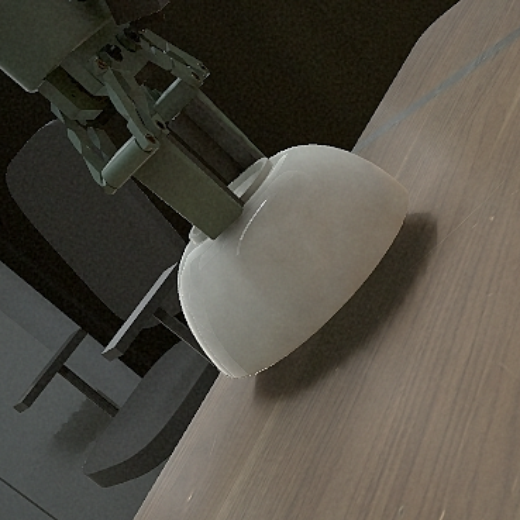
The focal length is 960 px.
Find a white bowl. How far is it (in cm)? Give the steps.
Position in the image: (324, 247)
Edge pixels: (194, 336), (369, 162)
Apparent size = sqrt((369 - 194)**2 + (336 - 162)**2) = 247 px
Actual size ~ 12.7 cm
Distance from the camera = focal length * actual size / apparent size = 960 * 12.7 / 247 = 49.4 cm
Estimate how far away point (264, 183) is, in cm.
48.6
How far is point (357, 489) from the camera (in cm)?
36.7
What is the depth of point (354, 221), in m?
0.470
